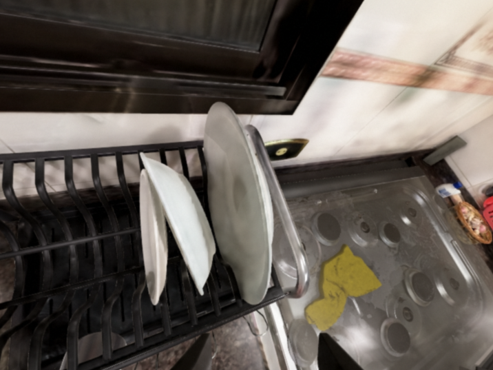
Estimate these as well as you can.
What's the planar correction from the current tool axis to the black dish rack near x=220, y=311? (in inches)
1.9 to the left, 4.6 down
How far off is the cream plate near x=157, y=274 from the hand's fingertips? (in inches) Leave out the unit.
6.2
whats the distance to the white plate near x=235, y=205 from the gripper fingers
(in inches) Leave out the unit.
9.2
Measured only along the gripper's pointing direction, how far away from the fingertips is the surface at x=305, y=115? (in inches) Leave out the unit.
14.6
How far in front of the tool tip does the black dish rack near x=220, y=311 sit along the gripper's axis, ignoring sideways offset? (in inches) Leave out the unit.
6.0
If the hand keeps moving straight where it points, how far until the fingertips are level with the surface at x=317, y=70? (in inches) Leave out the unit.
11.2
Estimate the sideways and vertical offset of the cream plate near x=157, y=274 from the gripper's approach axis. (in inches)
3.9 to the left, 1.7 down
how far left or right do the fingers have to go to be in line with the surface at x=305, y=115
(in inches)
3.5 to the right
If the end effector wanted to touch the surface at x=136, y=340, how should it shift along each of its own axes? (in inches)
5.1 to the left, 4.8 down, 4.6 forward
